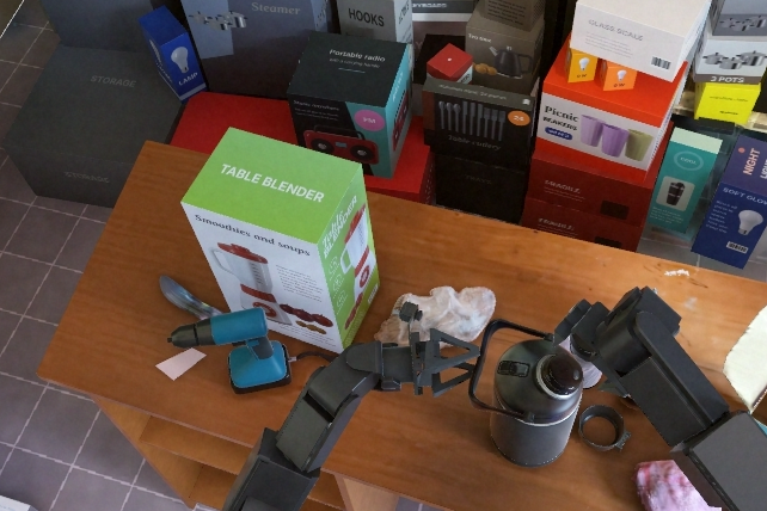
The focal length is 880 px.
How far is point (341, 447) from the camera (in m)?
1.543
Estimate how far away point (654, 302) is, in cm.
110.6
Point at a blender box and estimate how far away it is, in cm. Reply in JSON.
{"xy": [314, 263], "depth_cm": 136.4}
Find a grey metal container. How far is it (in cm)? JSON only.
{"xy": [525, 448], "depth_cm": 141.0}
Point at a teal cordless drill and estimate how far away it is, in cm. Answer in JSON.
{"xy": [267, 368], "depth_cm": 156.7}
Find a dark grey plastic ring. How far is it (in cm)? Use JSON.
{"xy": [611, 416], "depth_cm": 150.8}
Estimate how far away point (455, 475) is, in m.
1.494
